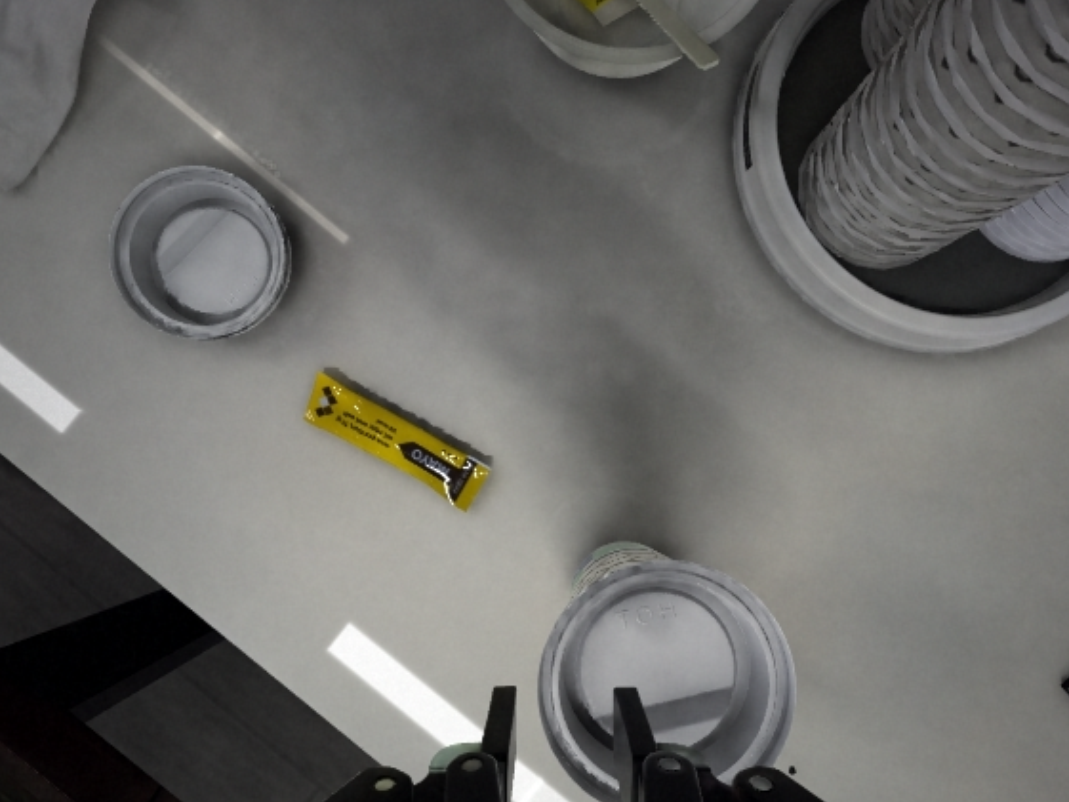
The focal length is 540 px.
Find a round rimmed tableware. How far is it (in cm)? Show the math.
Pixel: (161, 282)
Endpoints: (108, 252), (285, 252)
Apparent size = 285 − 108 = 177 px
Physical size ≈ 9.1 cm
Depth = focal length × physical size ÷ apparent size = 540 × 9.1 ÷ 177 = 27.8 cm
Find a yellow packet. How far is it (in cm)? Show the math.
Pixel: (469, 473)
Endpoints: (310, 394), (477, 489)
Apparent size = √((477 − 310)² + (489 − 394)²) = 192 px
Physical size ≈ 11.0 cm
Depth = focal length × physical size ÷ apparent size = 540 × 11.0 ÷ 192 = 30.9 cm
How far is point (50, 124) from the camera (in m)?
0.31
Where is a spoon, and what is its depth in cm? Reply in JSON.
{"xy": [700, 56], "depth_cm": 24.8}
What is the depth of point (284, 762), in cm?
114.9
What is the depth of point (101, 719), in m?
1.15
